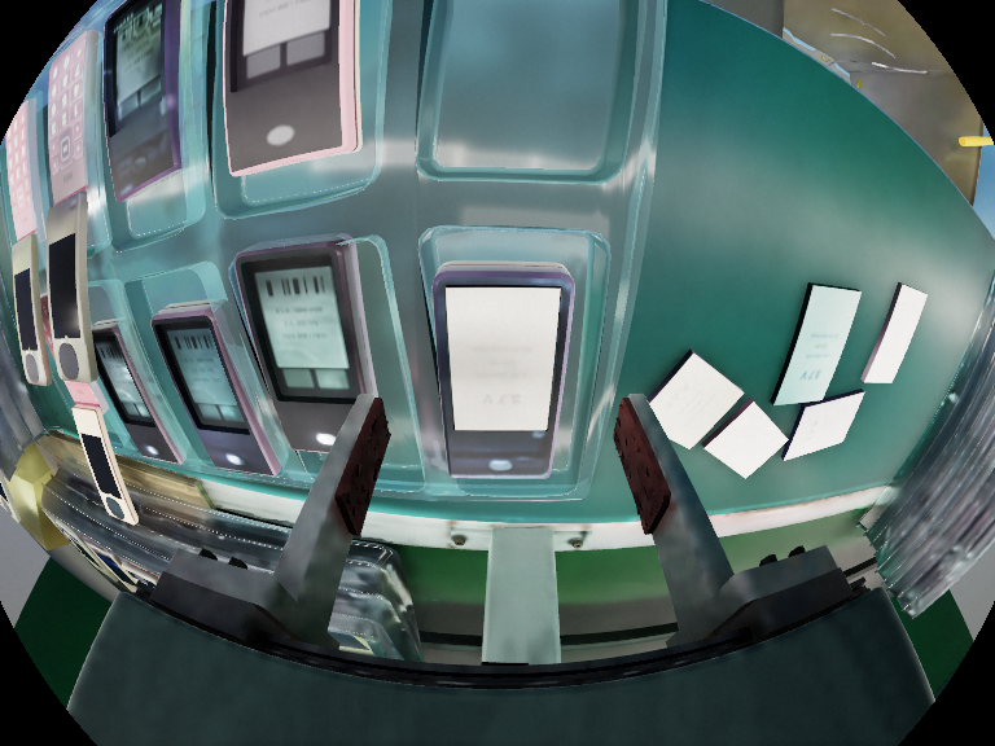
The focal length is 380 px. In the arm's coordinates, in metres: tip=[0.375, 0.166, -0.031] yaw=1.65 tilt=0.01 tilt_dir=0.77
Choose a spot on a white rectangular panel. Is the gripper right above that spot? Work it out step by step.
White rectangular panel: pixel (513, 384)
Going straight down, the gripper lands at: (500, 356)
Gap right in the picture ≈ 0.006 m
Gap up in the picture ≈ -0.014 m
Picture right, in the arm's axes = (cos(yaw), sin(yaw)) = (cos(1.65), sin(1.65)) = (-0.079, 0.997)
Picture up, in the arm's axes = (-sin(yaw), cos(yaw)) = (-0.997, -0.079)
Move = gap right * picture right + gap up * picture up = 0.006 * (-0.079, 0.997) + (-0.014) * (-0.997, -0.079) = (0.013, 0.007) m
Target = tip + move = (0.375, 0.166) + (0.013, 0.007) = (0.388, 0.173) m
Distance to move = sqrt(0.013^2 + 0.007^2) = 0.015 m
Lined up (within 0.02 m)? 0.015 < 0.02, so yes
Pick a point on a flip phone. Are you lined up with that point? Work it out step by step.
Flip phone: pixel (299, 113)
Going straight down, the gripper lands at: (500, 356)
Gap right in the picture ≈ -0.069 m
Gap up in the picture ≈ 0.098 m
Picture right, in the arm's axes = (cos(yaw), sin(yaw)) = (cos(1.65), sin(1.65)) = (-0.079, 0.997)
Picture up, in the arm's axes = (-sin(yaw), cos(yaw)) = (-0.997, -0.079)
Move = gap right * picture right + gap up * picture up = -0.069 * (-0.079, 0.997) + 0.098 * (-0.997, -0.079) = (-0.092, -0.077) m
Target = tip + move = (0.375, 0.166) + (-0.092, -0.077) = (0.283, 0.089) m
Distance to move = sqrt((-0.092)^2 + (-0.077)^2) = 0.120 m
Lined up (within 0.02 m)? 0.120 >= 0.02, so no
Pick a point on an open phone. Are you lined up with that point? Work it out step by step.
Open phone: pixel (80, 350)
Going straight down, the gripper lands at: (500, 356)
Gap right in the picture ≈ -0.231 m
Gap up in the picture ≈ 0.021 m
Picture right, in the arm's axes = (cos(yaw), sin(yaw)) = (cos(1.65), sin(1.65)) = (-0.079, 0.997)
Picture up, in the arm's axes = (-sin(yaw), cos(yaw)) = (-0.997, -0.079)
Move = gap right * picture right + gap up * picture up = -0.231 * (-0.079, 0.997) + 0.021 * (-0.997, -0.079) = (-0.003, -0.232) m
Target = tip + move = (0.375, 0.166) + (-0.003, -0.232) = (0.372, -0.066) m
Distance to move = sqrt((-0.003)^2 + (-0.232)^2) = 0.232 m
Lined up (within 0.02 m)? 0.232 >= 0.02, so no
